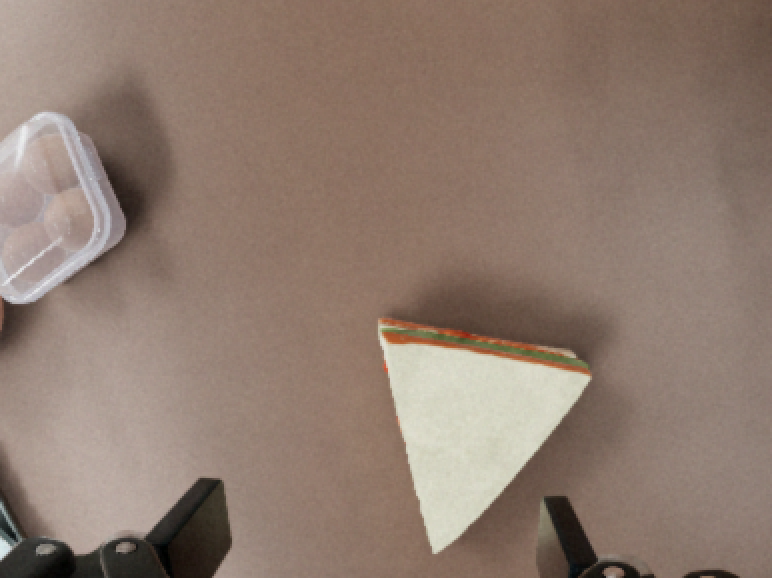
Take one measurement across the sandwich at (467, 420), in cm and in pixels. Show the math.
True size ≈ 10.1 cm
Edges: (404, 437), (581, 392)
Size in pixels = √((581 − 404)² + (437 − 392)²) = 183 px
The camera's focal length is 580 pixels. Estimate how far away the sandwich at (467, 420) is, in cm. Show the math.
Depth = focal length × true size ÷ size in pixels = 580 × 10.1 ÷ 183 = 32.0 cm
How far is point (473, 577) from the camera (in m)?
0.374
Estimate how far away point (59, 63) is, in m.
0.329
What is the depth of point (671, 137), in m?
0.333
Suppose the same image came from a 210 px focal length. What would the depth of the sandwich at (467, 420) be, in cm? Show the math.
Depth = focal length × true size ÷ size in pixels = 210 × 10.1 ÷ 183 = 11.6 cm
